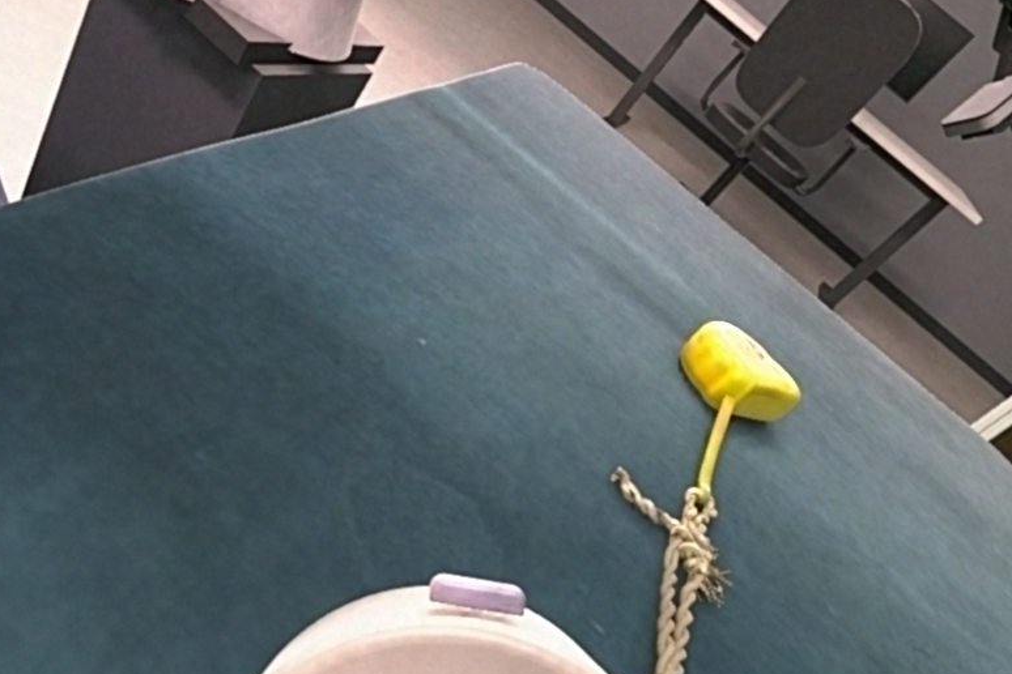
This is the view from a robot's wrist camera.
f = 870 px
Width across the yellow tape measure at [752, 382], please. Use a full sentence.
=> The yellow tape measure at [752, 382] is approximately 85 mm in width.
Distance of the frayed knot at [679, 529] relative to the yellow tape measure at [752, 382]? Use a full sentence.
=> The yellow tape measure at [752, 382] and the frayed knot at [679, 529] are 174 mm apart.
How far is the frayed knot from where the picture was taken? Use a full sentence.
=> From the lens, the frayed knot is about 427 mm away.
